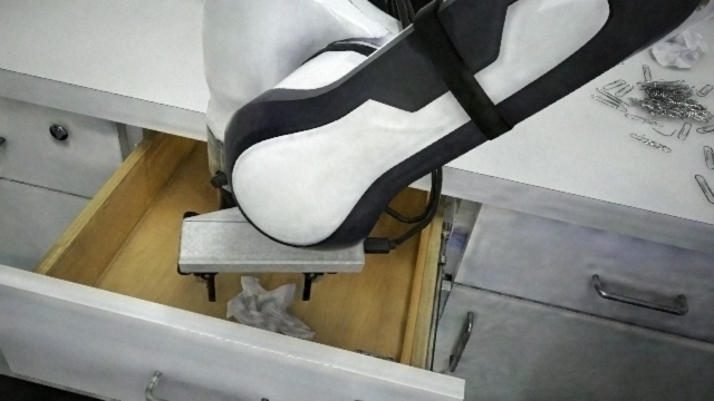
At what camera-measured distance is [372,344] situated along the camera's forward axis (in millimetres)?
612

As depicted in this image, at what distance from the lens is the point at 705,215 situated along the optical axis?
1.926 ft

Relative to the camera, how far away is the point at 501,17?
0.749ft

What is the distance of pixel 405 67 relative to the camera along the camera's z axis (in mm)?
252

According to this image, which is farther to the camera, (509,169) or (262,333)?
(509,169)

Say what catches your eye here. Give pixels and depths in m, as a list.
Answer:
- crumpled paper [249, 303]: 0.582 m

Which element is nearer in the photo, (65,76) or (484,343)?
(65,76)

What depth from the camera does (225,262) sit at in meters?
0.41

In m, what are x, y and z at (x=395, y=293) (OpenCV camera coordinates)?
(0.044, 0.107, 0.668)

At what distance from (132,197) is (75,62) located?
0.535 ft

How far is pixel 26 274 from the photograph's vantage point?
1.607 ft

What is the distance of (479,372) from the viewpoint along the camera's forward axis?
84.8cm

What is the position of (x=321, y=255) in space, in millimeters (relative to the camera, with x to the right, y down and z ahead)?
(-26, 41, 426)

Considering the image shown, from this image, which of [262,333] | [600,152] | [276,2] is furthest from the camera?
[600,152]

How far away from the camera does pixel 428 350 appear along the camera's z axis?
0.56 metres

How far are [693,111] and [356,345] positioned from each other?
1.687 feet

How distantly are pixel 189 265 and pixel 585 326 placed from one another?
541mm

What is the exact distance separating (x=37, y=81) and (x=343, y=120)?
1.626 feet
